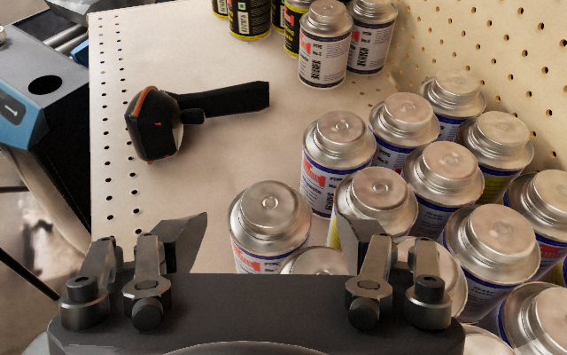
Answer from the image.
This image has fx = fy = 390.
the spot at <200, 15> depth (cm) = 65.1
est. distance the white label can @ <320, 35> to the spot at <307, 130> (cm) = 16.4
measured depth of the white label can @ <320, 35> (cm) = 46.7
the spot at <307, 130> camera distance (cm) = 36.4
